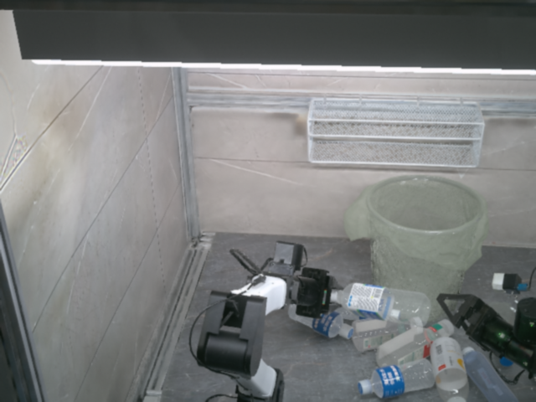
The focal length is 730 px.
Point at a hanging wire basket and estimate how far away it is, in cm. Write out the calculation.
Position in the image: (476, 121)
Opposite edges: (307, 133), (483, 134)
Span in pixels = √((483 - 307)² + (134 - 133)²) = 176 px
True span ≈ 45.3 cm
Distance = focal length · true span / span in pixels = 730 · 45.3 / 176 = 187.9 cm
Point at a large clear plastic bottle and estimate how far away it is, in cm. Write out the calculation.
Position in the image: (403, 301)
Opposite edges: (336, 295), (430, 311)
Span in pixels = √((430 - 336)² + (311 - 295)²) = 95 px
True span ≈ 20.4 cm
Distance = focal length · true span / span in pixels = 730 · 20.4 / 95 = 156.8 cm
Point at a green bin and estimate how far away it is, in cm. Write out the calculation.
Position in the image: (425, 199)
Opposite edges: (362, 190), (468, 267)
Span in pixels = √((468 - 362)² + (267 - 190)²) = 131 px
True span ≈ 30.5 cm
Distance = focal length · true span / span in pixels = 730 · 30.5 / 131 = 170.0 cm
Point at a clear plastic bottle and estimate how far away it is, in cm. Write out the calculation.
Position in the image: (417, 378)
Opposite edges: (372, 386), (433, 370)
Span in pixels = √((433 - 372)² + (386 - 370)²) = 63 px
True span ≈ 13.7 cm
Distance = focal length · true span / span in pixels = 730 · 13.7 / 63 = 158.7 cm
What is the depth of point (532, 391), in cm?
157.9
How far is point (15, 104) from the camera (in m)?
1.057
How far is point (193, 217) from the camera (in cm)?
214.0
